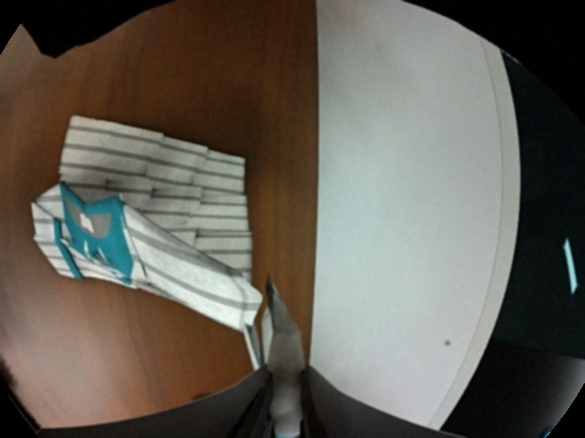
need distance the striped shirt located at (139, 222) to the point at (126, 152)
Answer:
9.3 inches.
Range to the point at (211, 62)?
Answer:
12.5 inches.
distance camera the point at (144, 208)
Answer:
10.2 inches.
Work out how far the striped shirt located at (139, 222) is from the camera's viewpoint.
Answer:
3.9 inches.
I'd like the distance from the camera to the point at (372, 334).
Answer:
15.8 inches.
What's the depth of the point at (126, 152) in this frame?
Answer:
10.0 inches.
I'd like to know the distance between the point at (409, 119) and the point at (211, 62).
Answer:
13.7 inches.
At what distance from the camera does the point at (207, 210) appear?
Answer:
11.3 inches.
